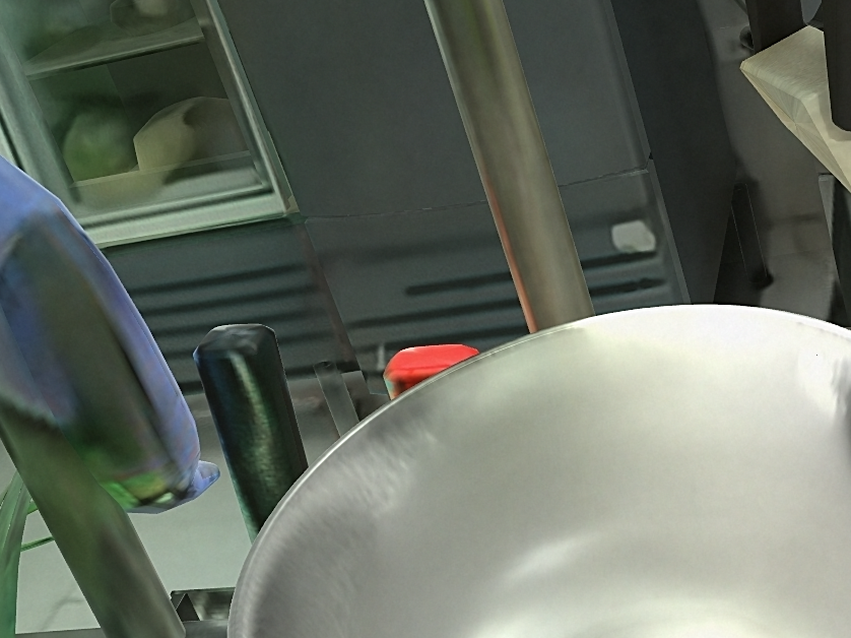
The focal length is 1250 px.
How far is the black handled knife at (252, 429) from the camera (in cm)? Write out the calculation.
Real size: about 3.4 cm
Edge pixels: (219, 440), (296, 416)
Apparent size = sqrt((296 - 219)^2 + (440 - 416)^2) = 81 px
Distance from the camera = focal length * real size / apparent size = 1250 * 3.4 / 81 = 52.5 cm
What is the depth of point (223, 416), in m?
0.54
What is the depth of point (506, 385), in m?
0.37
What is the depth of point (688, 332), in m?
0.36
